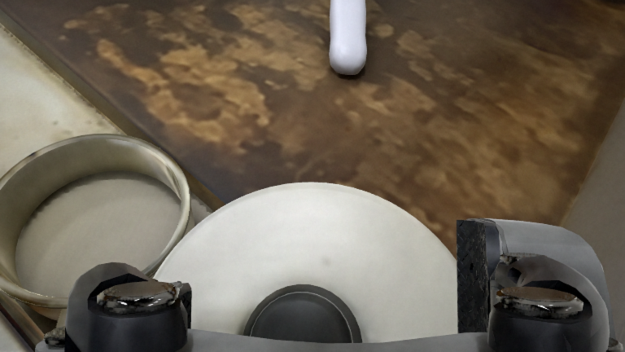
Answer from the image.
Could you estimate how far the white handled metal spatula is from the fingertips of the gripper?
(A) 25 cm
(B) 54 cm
(A)
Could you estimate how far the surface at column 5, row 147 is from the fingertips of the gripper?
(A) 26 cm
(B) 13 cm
(A)
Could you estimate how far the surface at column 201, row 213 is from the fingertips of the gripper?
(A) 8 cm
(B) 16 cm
(B)
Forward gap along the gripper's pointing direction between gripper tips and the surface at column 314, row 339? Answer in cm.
2 cm
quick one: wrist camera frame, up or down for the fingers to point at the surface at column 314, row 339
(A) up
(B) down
(B)
